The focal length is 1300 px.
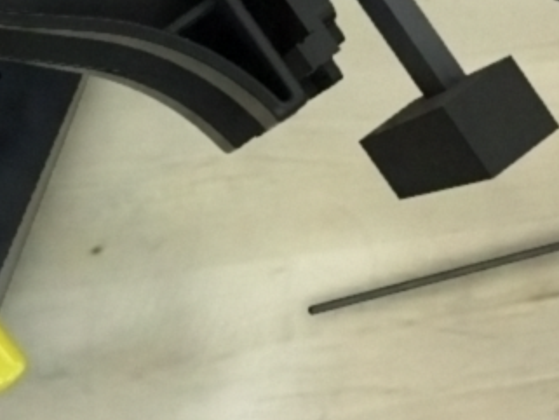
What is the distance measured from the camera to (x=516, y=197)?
0.700 meters

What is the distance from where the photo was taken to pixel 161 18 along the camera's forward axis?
0.369 metres

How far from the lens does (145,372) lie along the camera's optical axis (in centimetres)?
62.6

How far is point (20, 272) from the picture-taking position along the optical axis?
612 mm

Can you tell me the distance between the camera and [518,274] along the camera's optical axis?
0.696 meters

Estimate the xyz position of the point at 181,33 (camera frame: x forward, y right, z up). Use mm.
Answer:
(369, -27, 49)

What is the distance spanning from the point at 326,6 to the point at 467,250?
337mm

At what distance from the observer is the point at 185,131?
2.118ft

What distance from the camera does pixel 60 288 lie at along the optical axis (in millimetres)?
617

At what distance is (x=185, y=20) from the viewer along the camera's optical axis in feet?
1.179

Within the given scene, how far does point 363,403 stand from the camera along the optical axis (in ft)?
2.166

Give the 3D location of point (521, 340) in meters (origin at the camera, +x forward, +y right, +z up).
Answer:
(0.693, 0.128, -0.069)

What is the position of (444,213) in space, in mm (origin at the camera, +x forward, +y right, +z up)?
(686, 86, -2)
